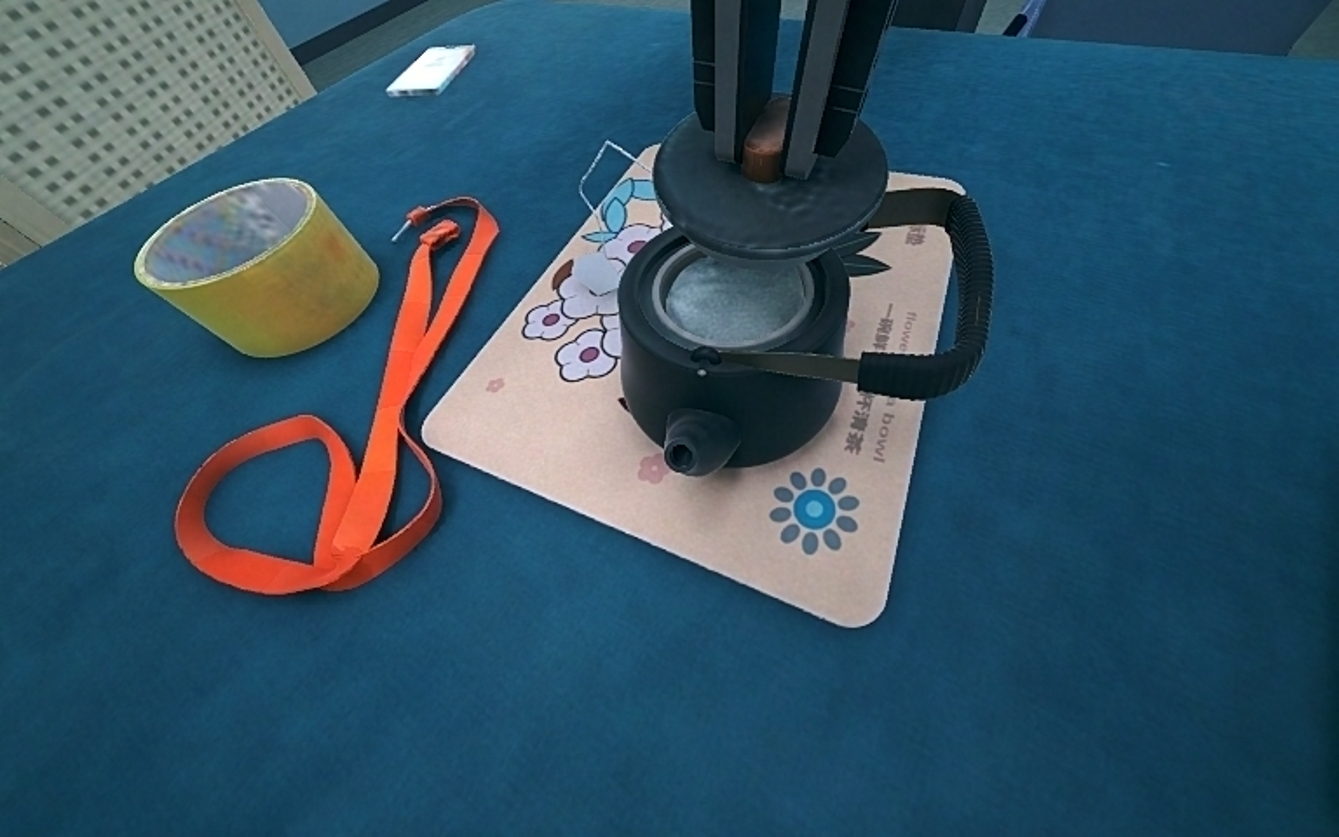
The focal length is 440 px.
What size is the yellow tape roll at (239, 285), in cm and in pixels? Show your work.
Actual span ≈ 10.2 cm
Edges: (199, 202), (317, 344)
Span in the image = √((317 − 199)² + (344 − 202)²) = 185 px
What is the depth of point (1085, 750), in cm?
12.6
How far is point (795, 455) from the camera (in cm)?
18.0
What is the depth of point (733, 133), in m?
0.104
